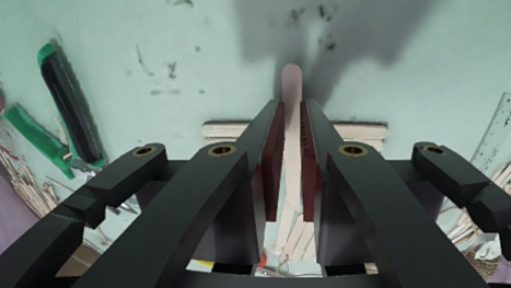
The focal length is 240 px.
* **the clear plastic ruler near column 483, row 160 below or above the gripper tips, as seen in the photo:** below
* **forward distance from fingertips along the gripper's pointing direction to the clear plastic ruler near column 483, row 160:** 23mm
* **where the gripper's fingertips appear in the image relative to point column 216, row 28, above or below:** below
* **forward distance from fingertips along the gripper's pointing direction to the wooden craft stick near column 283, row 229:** 50mm
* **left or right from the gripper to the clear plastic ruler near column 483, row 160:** right
